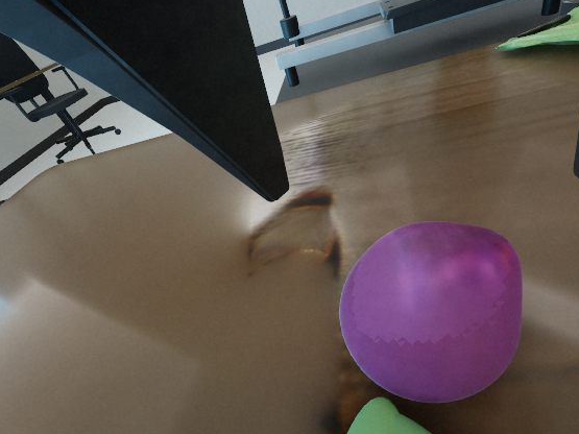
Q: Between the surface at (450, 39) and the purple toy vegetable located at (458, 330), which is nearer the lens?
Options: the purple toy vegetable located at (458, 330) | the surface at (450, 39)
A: the purple toy vegetable located at (458, 330)
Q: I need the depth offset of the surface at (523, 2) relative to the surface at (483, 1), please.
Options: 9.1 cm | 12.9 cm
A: 9.1 cm
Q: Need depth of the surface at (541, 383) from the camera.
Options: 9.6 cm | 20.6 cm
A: 9.6 cm
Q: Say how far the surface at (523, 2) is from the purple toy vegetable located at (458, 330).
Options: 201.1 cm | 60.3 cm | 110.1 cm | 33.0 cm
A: 60.3 cm
